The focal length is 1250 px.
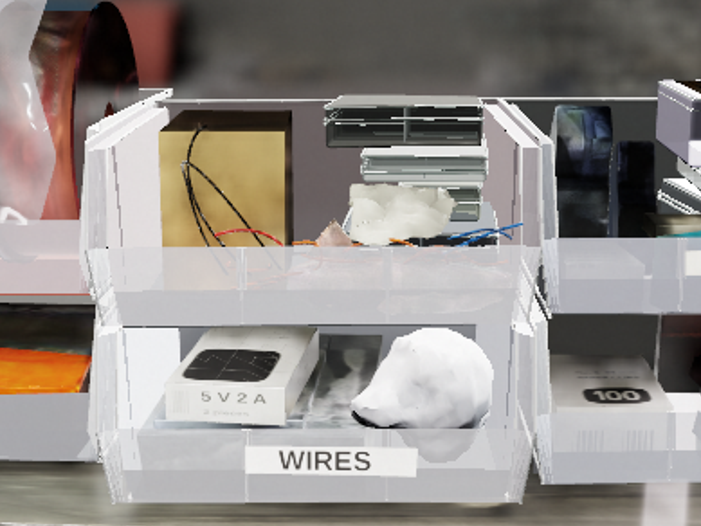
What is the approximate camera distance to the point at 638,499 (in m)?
0.842

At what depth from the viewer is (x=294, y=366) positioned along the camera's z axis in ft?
2.793

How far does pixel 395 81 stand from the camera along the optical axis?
1085 mm

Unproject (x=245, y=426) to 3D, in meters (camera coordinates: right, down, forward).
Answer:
(-0.069, 0.107, 0.823)

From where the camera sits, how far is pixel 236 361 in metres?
0.863

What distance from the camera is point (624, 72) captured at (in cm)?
106.8

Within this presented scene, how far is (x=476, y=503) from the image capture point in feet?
2.747

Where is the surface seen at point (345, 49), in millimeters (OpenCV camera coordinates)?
(-5, -183, 1082)

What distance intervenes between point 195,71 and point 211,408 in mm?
383

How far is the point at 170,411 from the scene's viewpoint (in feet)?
2.703

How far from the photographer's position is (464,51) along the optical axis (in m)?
1.075

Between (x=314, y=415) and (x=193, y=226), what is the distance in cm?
15.8

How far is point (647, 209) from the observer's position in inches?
36.99

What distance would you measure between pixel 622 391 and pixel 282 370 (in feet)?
0.824

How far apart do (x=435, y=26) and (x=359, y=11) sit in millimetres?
66

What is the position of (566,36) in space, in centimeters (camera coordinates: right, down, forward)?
(18.3, -19.2, 106.5)

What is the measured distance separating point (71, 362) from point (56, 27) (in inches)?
9.56
